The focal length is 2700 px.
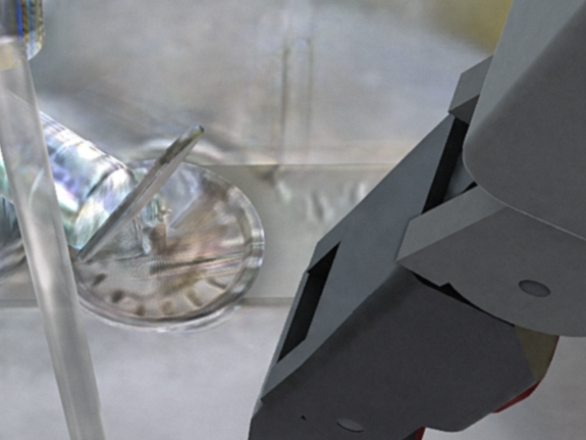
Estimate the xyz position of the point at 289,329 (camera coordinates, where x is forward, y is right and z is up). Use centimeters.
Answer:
(58.1, -0.1, -2.3)

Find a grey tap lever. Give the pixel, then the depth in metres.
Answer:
(123, 218), 0.850 metres

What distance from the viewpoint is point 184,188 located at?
3.186ft

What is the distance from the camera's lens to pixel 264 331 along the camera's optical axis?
95.6 cm

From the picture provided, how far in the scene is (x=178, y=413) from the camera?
3.260ft

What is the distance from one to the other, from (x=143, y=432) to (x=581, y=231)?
567 millimetres

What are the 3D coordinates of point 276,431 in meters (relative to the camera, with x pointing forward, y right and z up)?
(0.586, -0.004, -0.046)

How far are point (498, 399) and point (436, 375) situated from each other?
0.043ft

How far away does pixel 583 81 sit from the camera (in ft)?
1.338

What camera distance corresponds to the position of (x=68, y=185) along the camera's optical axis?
0.863 metres

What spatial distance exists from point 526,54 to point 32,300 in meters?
0.543

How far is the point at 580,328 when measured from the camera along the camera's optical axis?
488 millimetres

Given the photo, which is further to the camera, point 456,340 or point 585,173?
point 456,340

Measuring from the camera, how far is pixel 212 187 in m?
0.969

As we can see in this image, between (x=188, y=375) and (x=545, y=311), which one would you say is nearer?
(x=545, y=311)

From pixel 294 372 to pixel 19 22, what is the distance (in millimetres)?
112

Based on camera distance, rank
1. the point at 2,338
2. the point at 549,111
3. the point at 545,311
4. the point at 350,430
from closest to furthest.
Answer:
the point at 549,111, the point at 545,311, the point at 350,430, the point at 2,338

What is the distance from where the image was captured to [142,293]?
94.1 centimetres
